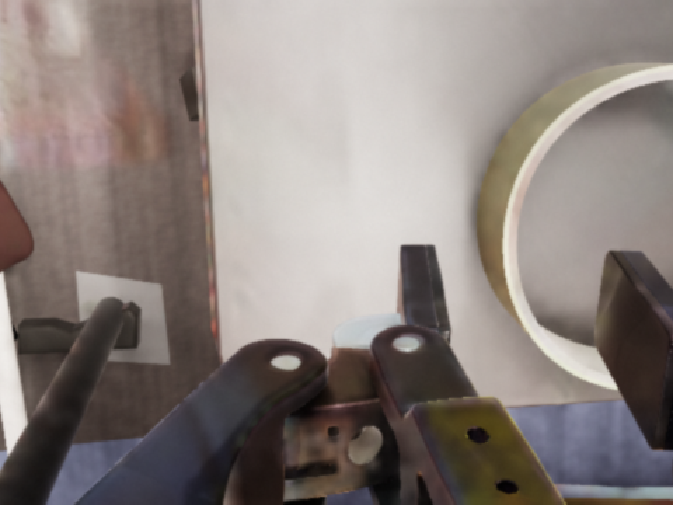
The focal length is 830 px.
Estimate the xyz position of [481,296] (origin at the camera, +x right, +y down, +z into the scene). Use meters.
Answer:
(0.040, 0.012, 0.230)

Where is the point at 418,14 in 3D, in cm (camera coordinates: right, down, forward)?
(2.1, -6.1, 21.3)

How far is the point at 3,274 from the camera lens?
1034mm

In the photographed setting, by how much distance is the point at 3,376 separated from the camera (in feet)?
3.417

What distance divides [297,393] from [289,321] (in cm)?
11.2

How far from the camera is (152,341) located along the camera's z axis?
1082mm

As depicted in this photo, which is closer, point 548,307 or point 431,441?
point 431,441

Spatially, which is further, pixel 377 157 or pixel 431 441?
pixel 377 157

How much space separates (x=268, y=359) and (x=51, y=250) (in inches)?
38.86

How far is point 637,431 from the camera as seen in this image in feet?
3.943

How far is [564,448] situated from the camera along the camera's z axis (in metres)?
1.192

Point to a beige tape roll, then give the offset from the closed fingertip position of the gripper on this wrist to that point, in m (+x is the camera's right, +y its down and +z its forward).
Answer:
(555, 112), offset (0.016, -0.041, 0.028)

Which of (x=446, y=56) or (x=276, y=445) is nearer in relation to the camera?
(x=276, y=445)

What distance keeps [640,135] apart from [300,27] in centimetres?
9.7

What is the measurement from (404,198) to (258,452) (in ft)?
0.415

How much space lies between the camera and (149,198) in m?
1.047

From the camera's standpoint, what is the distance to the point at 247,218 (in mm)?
218

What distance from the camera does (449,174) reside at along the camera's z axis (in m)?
0.222
